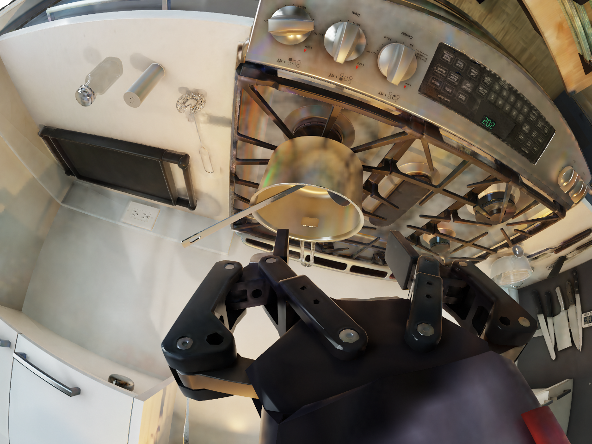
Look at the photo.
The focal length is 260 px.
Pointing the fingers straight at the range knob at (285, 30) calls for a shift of 39mm left and 184mm up.
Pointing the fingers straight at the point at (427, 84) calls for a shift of 152mm right and 140mm up.
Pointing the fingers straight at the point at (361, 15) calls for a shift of 53mm right and 216mm up.
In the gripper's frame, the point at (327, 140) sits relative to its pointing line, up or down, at 49mm up.
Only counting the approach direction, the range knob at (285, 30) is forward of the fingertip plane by 143mm.
